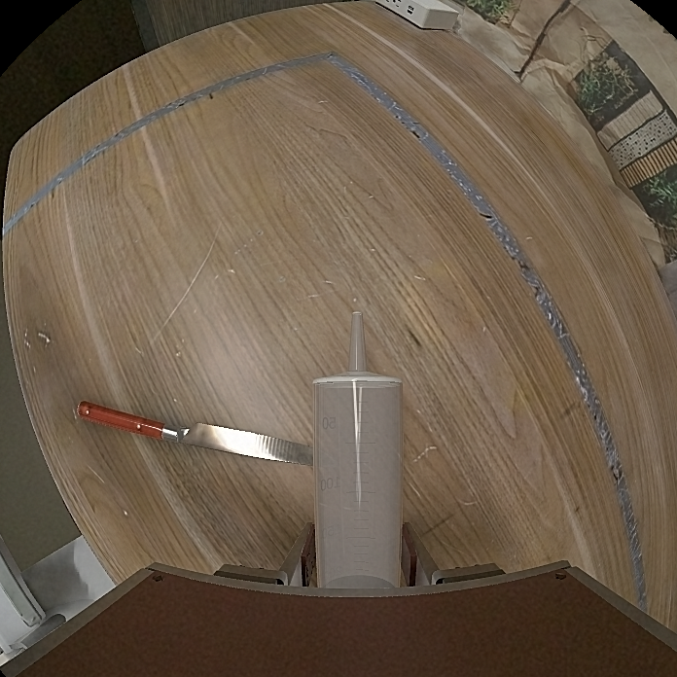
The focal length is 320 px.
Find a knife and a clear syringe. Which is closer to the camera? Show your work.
Knife: pixel (132, 422), depth ≈ 19.0 cm
Clear syringe: pixel (368, 557), depth ≈ 13.7 cm
Depths: 13.7 < 19.0
Closer: clear syringe
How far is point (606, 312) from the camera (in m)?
0.27
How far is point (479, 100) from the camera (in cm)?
28.0
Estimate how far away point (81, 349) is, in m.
0.20
